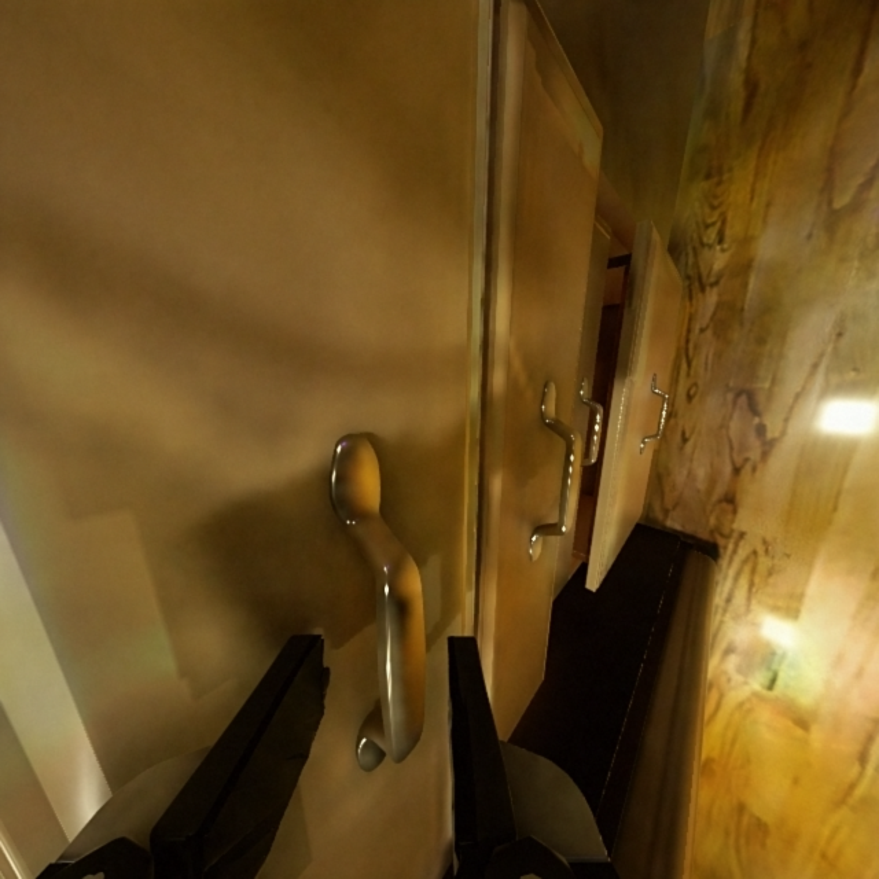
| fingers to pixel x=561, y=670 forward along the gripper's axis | 27.7 cm |
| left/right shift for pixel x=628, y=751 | 20.4 cm to the right |
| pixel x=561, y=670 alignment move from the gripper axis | 16.6 cm to the right and 23.9 cm down |
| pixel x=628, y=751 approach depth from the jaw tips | 20.5 cm |
